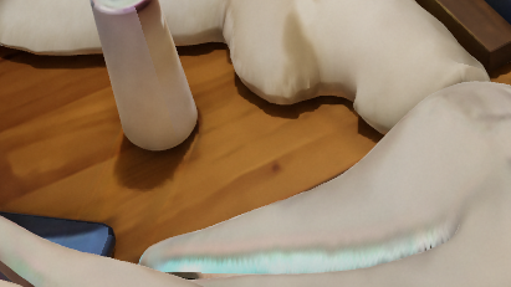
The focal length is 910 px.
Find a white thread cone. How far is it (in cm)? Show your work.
Position in the image: (151, 54)
Edges: (108, 70), (177, 52)
Apparent span = √((177 − 108)² + (70 − 52)²) = 71 px
Real span ≈ 4.1 cm
Distance = focal length × real span ÷ apparent span = 910 × 4.1 ÷ 71 = 52.5 cm
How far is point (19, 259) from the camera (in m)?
0.458
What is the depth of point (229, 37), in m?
0.623
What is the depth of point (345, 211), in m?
0.507
